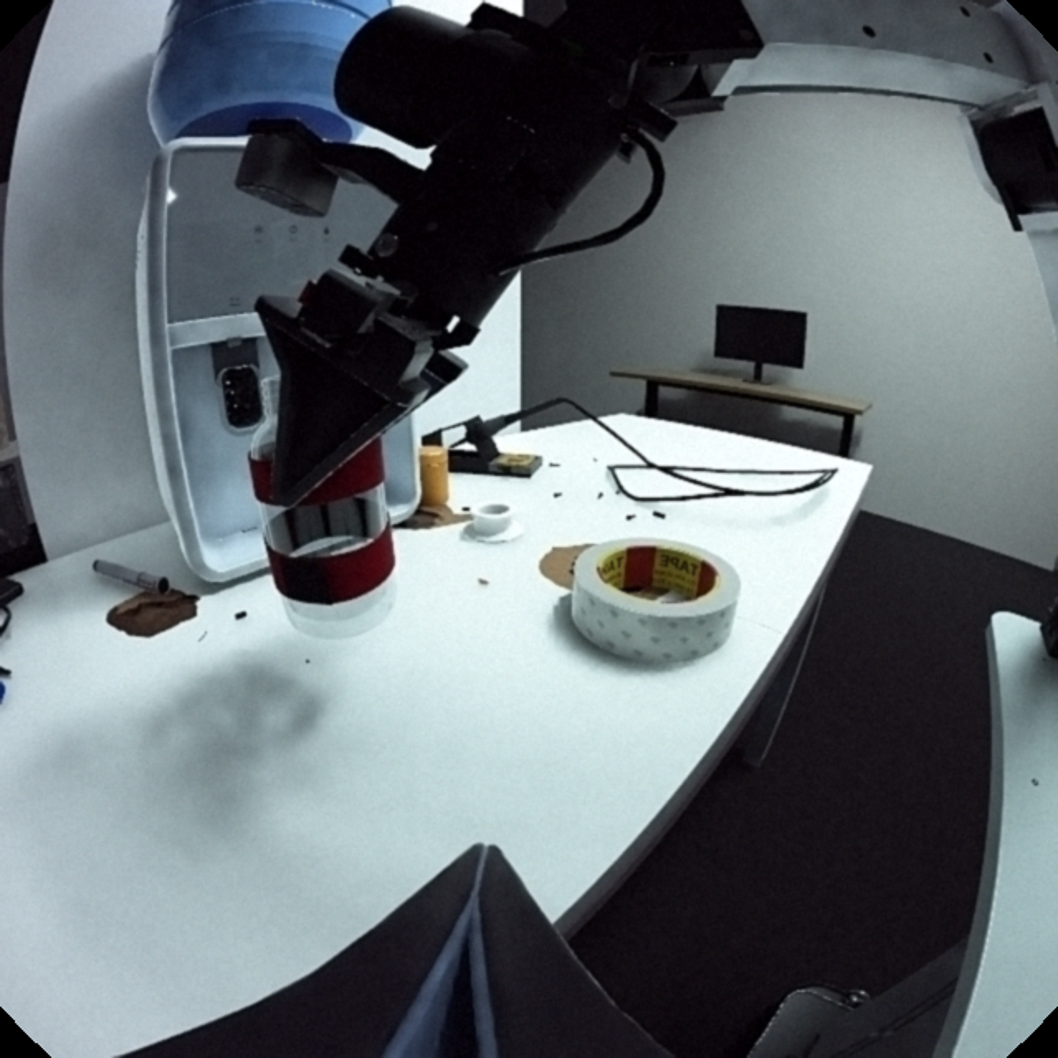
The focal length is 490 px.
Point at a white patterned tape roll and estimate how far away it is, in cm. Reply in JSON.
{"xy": [650, 627], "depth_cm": 27.4}
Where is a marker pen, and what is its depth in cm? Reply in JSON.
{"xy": [136, 579], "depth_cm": 33.5}
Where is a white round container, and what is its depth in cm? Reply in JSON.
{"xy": [498, 519], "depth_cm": 44.6}
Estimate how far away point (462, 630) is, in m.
0.32
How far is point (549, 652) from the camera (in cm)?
29.6
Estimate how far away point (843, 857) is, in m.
0.74
